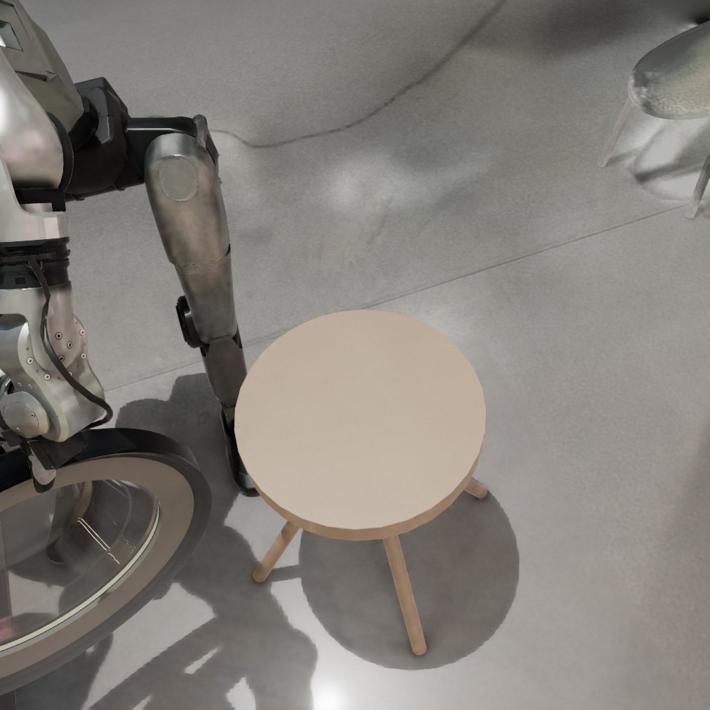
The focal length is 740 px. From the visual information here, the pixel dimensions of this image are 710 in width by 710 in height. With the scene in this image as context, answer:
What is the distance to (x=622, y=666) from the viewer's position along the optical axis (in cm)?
122.9

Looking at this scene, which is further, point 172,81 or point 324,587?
point 172,81

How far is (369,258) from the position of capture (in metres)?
1.768

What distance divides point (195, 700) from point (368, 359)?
2.175ft

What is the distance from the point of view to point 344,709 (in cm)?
121.7

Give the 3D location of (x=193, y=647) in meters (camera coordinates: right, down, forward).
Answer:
(-0.280, 0.506, 1.287)

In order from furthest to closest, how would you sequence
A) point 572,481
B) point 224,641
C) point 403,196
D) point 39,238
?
1. point 403,196
2. point 572,481
3. point 224,641
4. point 39,238

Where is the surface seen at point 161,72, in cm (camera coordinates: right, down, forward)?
(-58.1, -84.9, 224.0)

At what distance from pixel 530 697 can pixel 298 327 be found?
0.712 meters

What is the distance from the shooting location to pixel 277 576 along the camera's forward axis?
1.349 meters

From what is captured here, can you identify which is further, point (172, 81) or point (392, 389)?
point (172, 81)

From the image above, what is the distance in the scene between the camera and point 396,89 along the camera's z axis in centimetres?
212.4

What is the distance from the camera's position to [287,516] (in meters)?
0.947

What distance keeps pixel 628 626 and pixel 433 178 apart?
1.149m

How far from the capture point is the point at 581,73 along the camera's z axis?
6.943ft

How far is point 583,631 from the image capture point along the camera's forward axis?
1.263 metres

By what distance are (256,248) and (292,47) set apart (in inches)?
32.41
